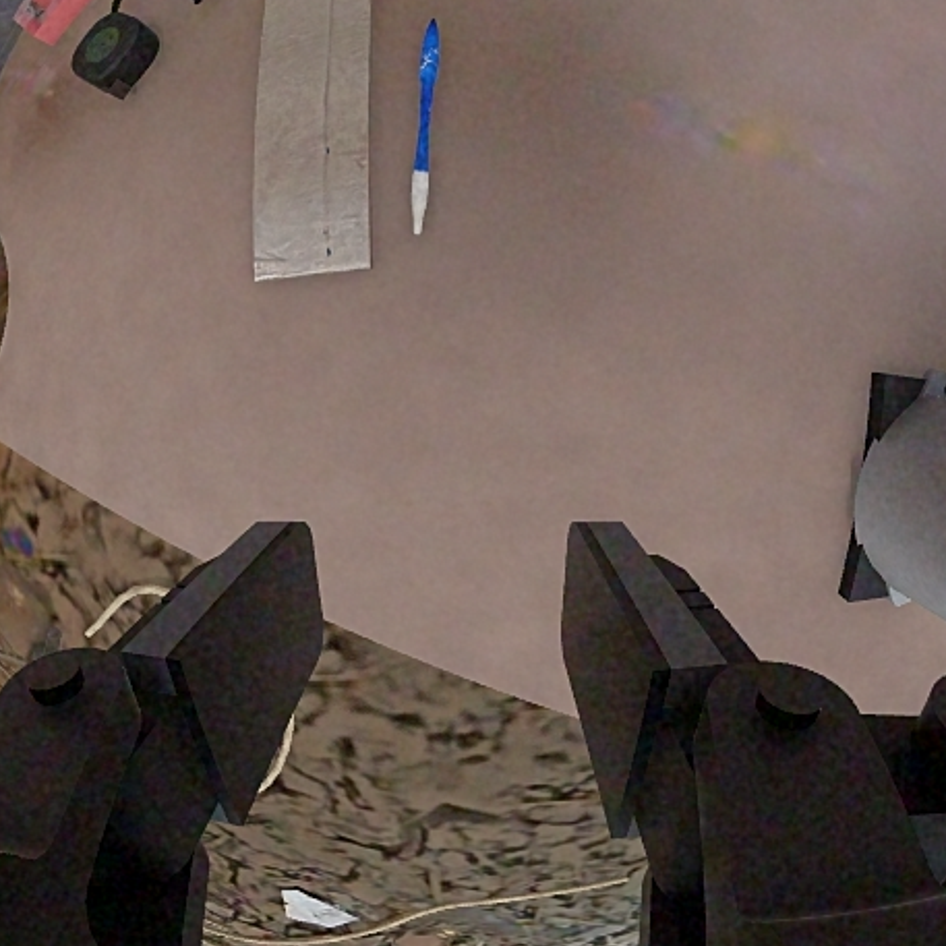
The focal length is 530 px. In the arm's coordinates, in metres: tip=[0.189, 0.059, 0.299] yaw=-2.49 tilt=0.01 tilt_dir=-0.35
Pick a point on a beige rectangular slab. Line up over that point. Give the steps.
Beige rectangular slab: pixel (328, 83)
Spot straight below the gripper: (470, 399)
Offset right in the picture ≈ -0.083 m
Offset up in the picture ≈ 0.201 m
Picture right, in the arm's axes = (cos(yaw), sin(yaw)) = (cos(-2.49), sin(-2.49)) = (-0.795, -0.606)
Picture up, in the arm's axes = (-sin(yaw), cos(yaw)) = (0.606, -0.795)
Move = offset right × picture right + offset up × picture up = -0.083 × (-0.795, -0.606) + 0.201 × (0.606, -0.795) = (0.188, -0.109) m
New position = tip + move = (0.189, 0.059) + (0.188, -0.109) = (0.377, -0.050) m
Distance to move = √(0.188² + (-0.109)²) = 0.217 m
Lined up to begin with (within 0.02 m)? 0.217 ≥ 0.02, so no
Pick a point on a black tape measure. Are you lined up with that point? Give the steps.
Black tape measure: pixel (106, 48)
Spot straight below the gripper: (470, 399)
Offset right in the picture ≈ -0.242 m
Offset up in the picture ≈ 0.265 m
Picture right, in the arm's axes = (cos(yaw), sin(yaw)) = (cos(-2.49), sin(-2.49)) = (-0.795, -0.606)
Picture up, in the arm's axes = (-sin(yaw), cos(yaw)) = (0.606, -0.795)
Move = offset right × picture right + offset up × picture up = -0.242 × (-0.795, -0.606) + 0.265 × (0.606, -0.795) = (0.353, -0.064) m
New position = tip + move = (0.189, 0.059) + (0.353, -0.064) = (0.542, -0.005) m
Distance to move = √(0.353² + (-0.064)²) = 0.359 m
Lined up (within 0.02 m)? 0.359 ≥ 0.02, so no
